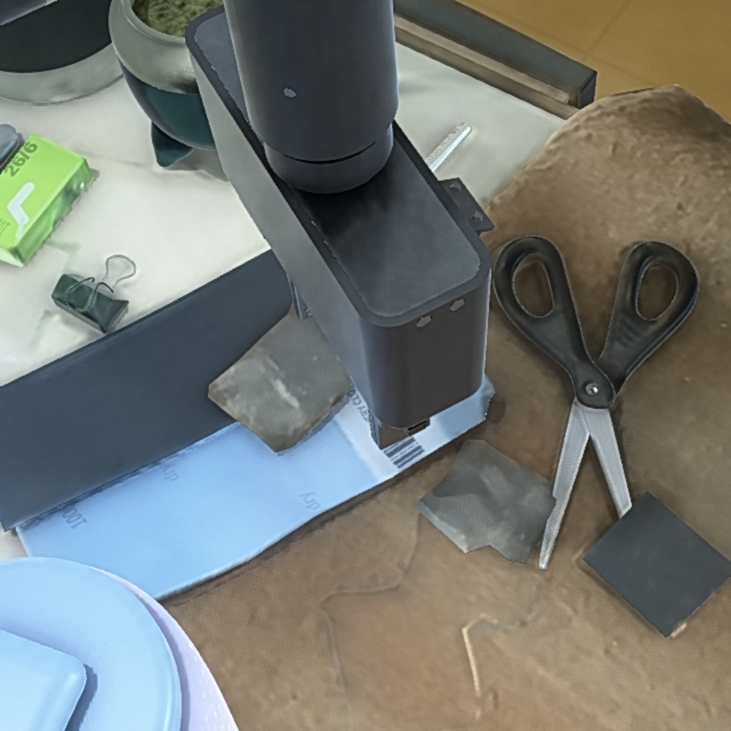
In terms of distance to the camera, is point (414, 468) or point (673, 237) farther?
point (673, 237)

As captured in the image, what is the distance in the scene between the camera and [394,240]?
43.4 cm

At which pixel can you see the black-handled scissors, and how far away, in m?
[554,332], 0.654 m

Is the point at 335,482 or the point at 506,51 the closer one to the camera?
the point at 335,482

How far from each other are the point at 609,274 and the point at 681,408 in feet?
0.260

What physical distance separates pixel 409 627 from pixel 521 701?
0.187 feet

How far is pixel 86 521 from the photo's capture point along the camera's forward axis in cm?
62.9

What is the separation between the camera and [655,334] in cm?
65.0

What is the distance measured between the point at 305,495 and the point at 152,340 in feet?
0.382

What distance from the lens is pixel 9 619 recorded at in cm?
36.8

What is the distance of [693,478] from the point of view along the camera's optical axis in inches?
24.51

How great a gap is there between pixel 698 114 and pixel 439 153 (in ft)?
0.468

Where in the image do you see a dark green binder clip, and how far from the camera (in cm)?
(78, 295), 67.9 cm

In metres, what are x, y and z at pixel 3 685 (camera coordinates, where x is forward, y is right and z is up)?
(0.348, -0.091, -0.080)

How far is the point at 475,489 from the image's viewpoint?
0.623m

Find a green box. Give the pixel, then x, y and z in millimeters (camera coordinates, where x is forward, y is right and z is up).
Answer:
(37, 211), at (703, -167, 78)

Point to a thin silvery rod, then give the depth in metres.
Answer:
[439, 158], 0.715 metres

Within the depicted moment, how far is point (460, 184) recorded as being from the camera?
53.2 centimetres

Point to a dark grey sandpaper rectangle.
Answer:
(671, 571)

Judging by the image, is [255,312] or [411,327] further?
[255,312]

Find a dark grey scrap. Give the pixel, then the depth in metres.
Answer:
(479,511), 0.619 metres

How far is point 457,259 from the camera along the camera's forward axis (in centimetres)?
42.9

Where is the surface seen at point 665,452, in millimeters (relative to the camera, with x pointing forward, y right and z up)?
(629, 136, -40)
